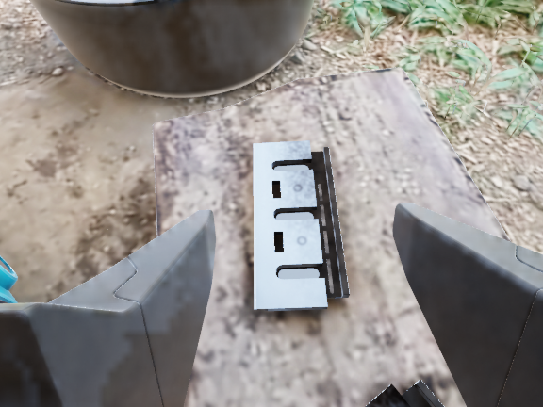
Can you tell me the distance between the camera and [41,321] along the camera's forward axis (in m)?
0.038

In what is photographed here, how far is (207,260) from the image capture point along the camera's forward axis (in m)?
0.097

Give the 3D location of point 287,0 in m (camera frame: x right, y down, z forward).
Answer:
(0.010, -0.130, 0.247)

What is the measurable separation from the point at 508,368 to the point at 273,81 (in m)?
0.271

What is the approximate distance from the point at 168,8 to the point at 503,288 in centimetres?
21.1

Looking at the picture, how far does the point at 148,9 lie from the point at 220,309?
164 millimetres

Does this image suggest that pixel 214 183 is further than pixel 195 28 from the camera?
No

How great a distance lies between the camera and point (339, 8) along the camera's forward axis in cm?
34.5

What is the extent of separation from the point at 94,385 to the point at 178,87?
25.6 cm

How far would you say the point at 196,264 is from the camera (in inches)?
3.46

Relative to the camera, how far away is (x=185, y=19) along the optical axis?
222 millimetres

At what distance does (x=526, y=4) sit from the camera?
0.310 meters

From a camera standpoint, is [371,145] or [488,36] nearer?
[371,145]

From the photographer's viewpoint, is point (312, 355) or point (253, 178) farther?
point (253, 178)

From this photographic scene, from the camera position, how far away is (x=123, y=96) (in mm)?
300

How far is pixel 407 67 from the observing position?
0.315 metres

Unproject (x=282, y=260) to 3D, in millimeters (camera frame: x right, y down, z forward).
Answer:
(4, 23, 156)
